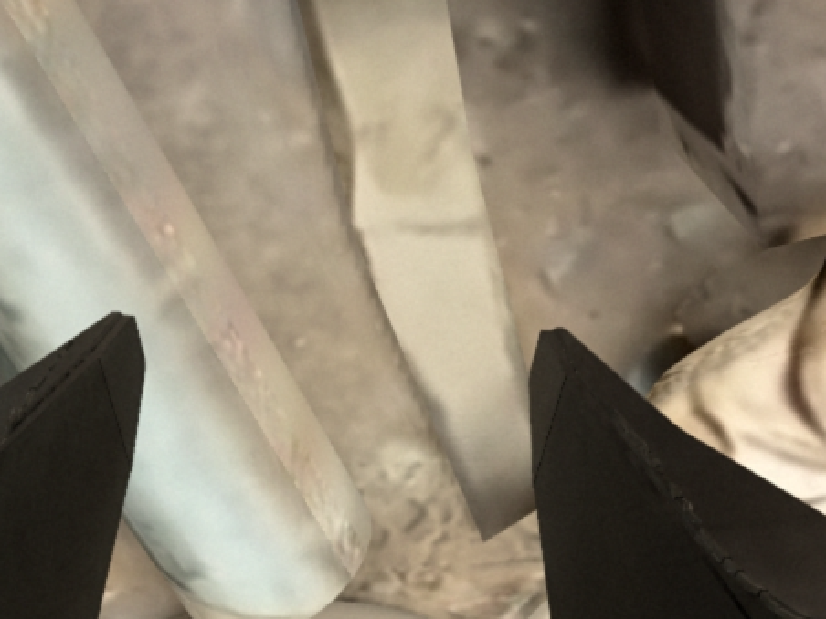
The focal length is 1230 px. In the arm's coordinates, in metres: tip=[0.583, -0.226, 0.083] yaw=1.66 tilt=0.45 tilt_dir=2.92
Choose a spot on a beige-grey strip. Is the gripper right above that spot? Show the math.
Beige-grey strip: pixel (393, 132)
Where the gripper would land: (276, 18)
Offset right in the image ≈ 0.025 m
Offset up in the image ≈ -0.024 m
Image right, in the arm's axes = (cos(yaw), sin(yaw)) = (cos(1.66), sin(1.66)) = (-0.089, 0.996)
Image up, in the arm's axes = (-sin(yaw), cos(yaw)) = (-0.996, -0.089)
Move = offset right * image right + offset up * image up = 0.025 * (-0.089, 0.996) + (-0.024) * (-0.996, -0.089) = (0.022, 0.027) m
Target = tip + move = (0.583, -0.226) + (0.022, 0.027) = (0.605, -0.199) m
Length of the move = sqrt(0.022^2 + 0.027^2) = 0.035 m
Lined up (within 0.02 m)? 0.035 >= 0.02, so no
